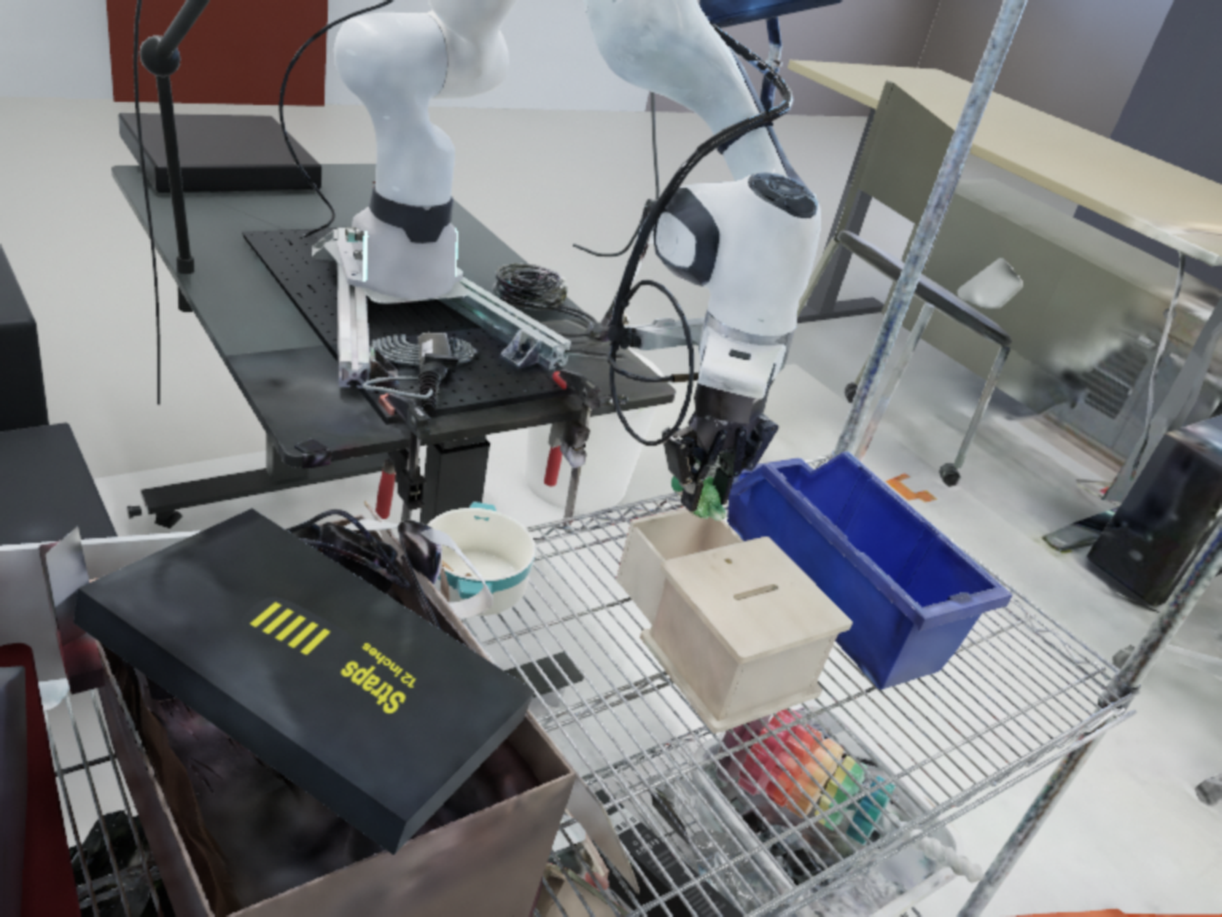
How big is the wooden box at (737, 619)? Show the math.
Real span ≈ 26.0 cm
Endpoints: (656, 514), (801, 702)
Span in pixels = √((801 − 656)² + (702 − 514)²) = 237 px
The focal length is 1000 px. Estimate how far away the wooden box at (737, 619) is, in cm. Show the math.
Distance = focal length × real span / span in pixels = 1000 × 26.0 / 237 = 109.7 cm
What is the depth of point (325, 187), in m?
1.972
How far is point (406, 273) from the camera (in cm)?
149.0
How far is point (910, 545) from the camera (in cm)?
120.2
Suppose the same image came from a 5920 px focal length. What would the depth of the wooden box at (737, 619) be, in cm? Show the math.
Distance = focal length × real span / span in pixels = 5920 × 26.0 / 237 = 649.5 cm
